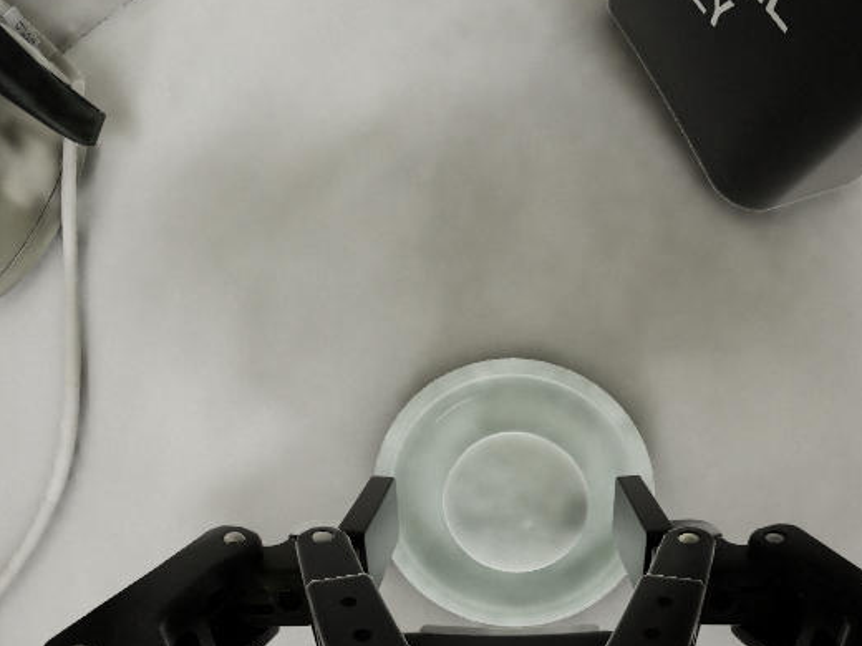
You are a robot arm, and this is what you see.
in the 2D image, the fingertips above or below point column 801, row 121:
below
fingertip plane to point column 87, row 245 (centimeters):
7.8
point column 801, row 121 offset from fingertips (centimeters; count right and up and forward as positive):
[+10.4, +12.2, +0.9]
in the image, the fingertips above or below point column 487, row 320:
below
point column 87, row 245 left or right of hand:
left
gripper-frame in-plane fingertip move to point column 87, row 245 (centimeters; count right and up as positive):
[-23.6, +8.2]
